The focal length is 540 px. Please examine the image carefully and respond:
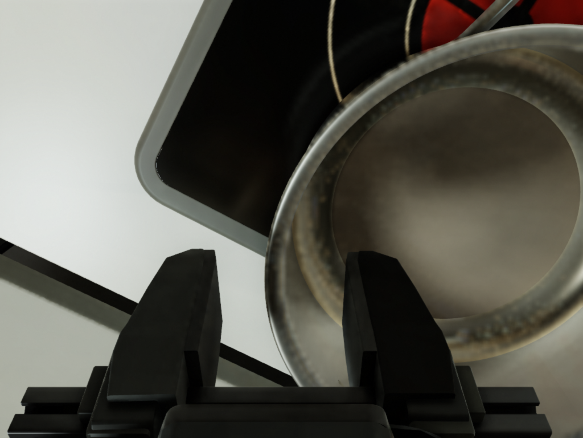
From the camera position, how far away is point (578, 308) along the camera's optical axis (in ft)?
0.613

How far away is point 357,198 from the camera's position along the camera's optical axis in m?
0.181

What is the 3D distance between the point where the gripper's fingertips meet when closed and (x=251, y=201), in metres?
0.051

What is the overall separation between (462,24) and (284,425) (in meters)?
0.137

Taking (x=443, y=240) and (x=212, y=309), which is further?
(x=443, y=240)

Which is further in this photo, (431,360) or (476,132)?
(476,132)

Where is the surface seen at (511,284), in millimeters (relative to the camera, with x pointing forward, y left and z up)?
(192, -78, -23)

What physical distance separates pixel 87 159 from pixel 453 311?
13.9 centimetres

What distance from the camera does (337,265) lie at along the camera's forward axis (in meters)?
0.190

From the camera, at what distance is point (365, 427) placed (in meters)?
0.065

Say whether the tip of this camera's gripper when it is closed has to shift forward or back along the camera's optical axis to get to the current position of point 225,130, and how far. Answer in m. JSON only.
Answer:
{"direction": "forward", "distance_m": 0.036}

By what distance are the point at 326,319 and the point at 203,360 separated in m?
0.081

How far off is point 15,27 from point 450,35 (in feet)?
0.437

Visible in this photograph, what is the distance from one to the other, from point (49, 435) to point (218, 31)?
118 mm

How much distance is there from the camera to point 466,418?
91 millimetres

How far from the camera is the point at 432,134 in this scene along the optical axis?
0.173m

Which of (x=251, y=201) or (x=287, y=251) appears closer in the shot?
(x=287, y=251)

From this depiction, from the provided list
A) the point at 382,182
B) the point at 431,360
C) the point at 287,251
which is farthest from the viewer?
the point at 382,182

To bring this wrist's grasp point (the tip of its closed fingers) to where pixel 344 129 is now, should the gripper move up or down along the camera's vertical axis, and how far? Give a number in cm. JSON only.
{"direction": "up", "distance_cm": 3.6}

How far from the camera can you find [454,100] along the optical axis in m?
0.169

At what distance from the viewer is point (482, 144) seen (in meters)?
0.174

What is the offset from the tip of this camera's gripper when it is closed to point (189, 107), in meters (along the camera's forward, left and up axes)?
(0.034, 0.030, 0.051)

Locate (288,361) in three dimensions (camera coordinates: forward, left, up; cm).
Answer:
(14.3, 0.1, -3.8)

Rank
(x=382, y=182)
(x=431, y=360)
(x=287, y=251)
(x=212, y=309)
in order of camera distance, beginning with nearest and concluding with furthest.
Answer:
1. (x=431, y=360)
2. (x=212, y=309)
3. (x=287, y=251)
4. (x=382, y=182)

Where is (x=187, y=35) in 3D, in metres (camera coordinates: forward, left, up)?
(0.167, 0.032, 0.057)

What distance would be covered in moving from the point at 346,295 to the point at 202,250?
3.6 centimetres

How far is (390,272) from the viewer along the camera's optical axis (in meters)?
0.123
